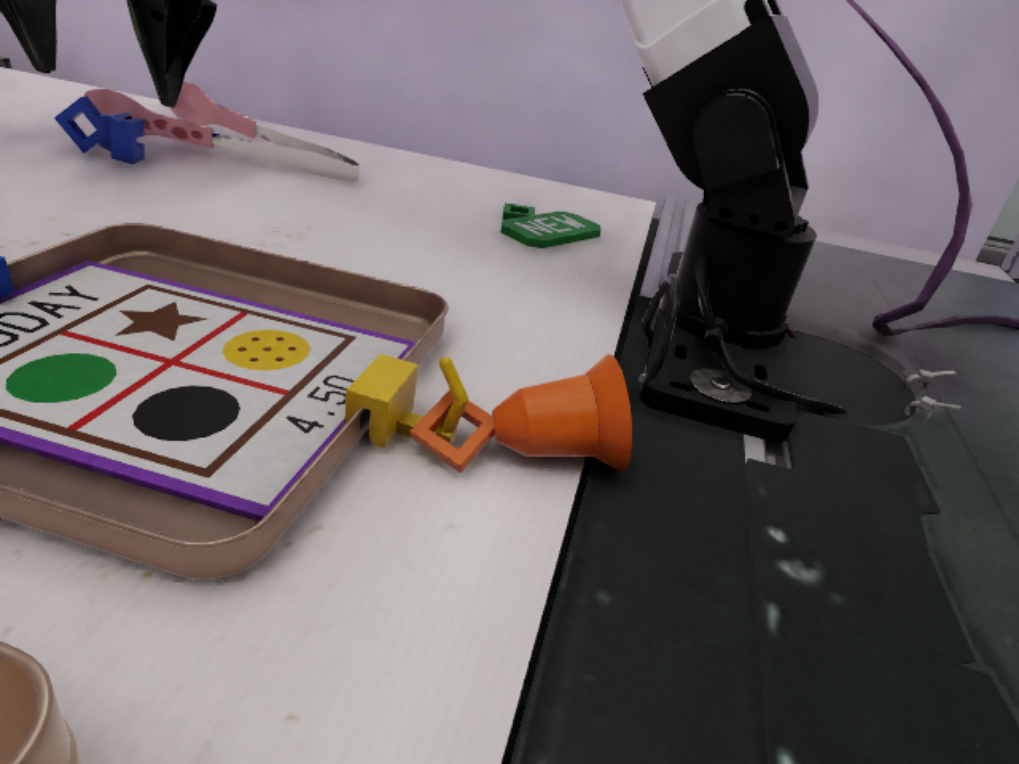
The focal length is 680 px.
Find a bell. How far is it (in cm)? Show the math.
Location: (591, 406)
Edge pixels: (425, 414), (630, 412)
Apparent span = sqrt((630 - 425)^2 + (414 - 412)^2) = 205 px
Physical span: about 7.6 cm
Depth = focal length * physical span / apparent span = 680 * 7.6 / 205 = 25.2 cm
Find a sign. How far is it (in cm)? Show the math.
Location: (562, 229)
Edge pixels: (501, 222), (598, 237)
Apparent span = sqrt((598 - 501)^2 + (237 - 222)^2) = 98 px
Physical span: about 7.4 cm
Depth = focal length * physical span / apparent span = 680 * 7.4 / 98 = 51.3 cm
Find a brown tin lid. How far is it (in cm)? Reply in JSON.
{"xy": [180, 549], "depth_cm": 18.6}
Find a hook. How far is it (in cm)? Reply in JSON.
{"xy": [387, 409], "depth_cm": 24.6}
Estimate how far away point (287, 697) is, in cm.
16.9
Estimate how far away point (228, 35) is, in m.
0.694
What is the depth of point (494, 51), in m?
0.638
